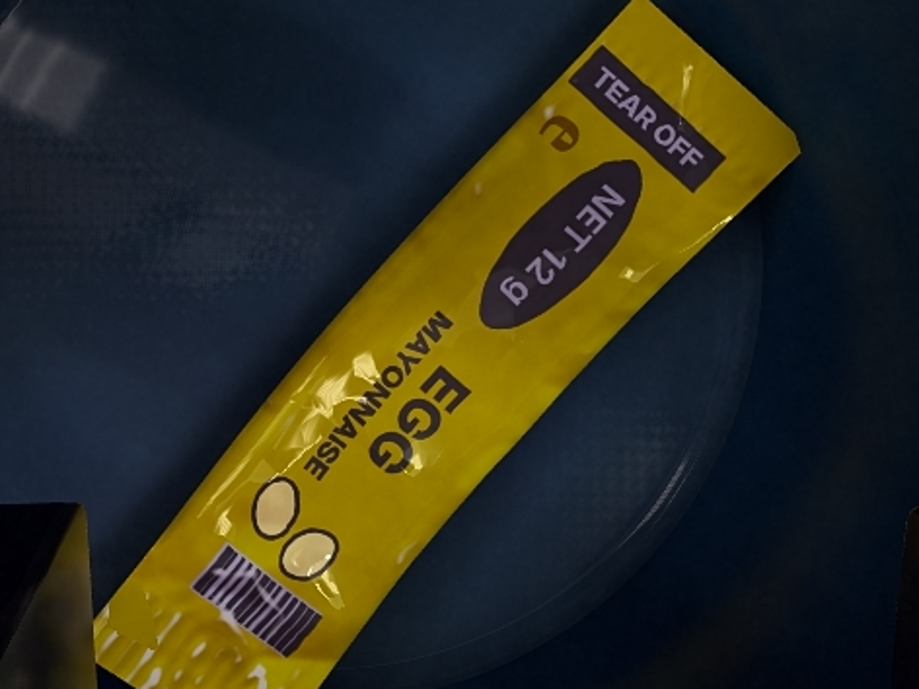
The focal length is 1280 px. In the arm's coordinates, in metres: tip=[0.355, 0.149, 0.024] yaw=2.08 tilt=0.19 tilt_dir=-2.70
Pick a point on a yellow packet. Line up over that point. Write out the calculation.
Yellow packet: pixel (481, 347)
Going straight down, the gripper lands at: (457, 423)
Offset right in the picture ≈ 0.003 m
Offset up in the picture ≈ 0.010 m
Picture right, in the arm's axes = (cos(yaw), sin(yaw)) = (cos(2.08), sin(2.08)) = (-0.487, 0.873)
Picture up, in the arm's axes = (-sin(yaw), cos(yaw)) = (-0.873, -0.487)
Move = offset right · picture right + offset up · picture up = 0.003 · (-0.487, 0.873) + 0.010 · (-0.873, -0.487) = (-0.010, -0.002) m
Goal = tip + move = (0.355, 0.149) + (-0.010, -0.002) = (0.345, 0.147) m
Length of the move = √((-0.010)² + (-0.002)²) = 0.010 m
Already lined up (within 0.02 m)? 0.010 < 0.02, so yes
